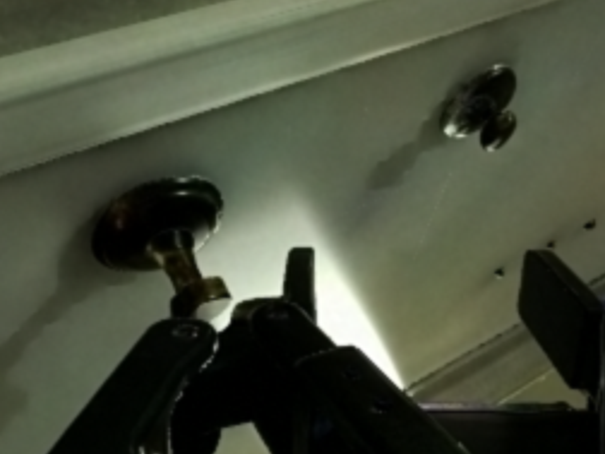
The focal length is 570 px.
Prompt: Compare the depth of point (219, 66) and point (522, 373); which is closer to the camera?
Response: point (219, 66)

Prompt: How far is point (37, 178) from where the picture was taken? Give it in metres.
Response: ~0.23 m

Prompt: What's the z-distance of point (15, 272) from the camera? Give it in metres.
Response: ~0.27 m

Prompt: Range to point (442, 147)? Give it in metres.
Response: ~0.37 m

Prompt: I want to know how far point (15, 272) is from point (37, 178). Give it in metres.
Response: ~0.06 m

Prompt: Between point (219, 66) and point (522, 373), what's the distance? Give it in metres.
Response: ~1.22 m

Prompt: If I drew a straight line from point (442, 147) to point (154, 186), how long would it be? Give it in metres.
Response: ~0.20 m

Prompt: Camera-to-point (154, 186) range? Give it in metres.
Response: ~0.26 m

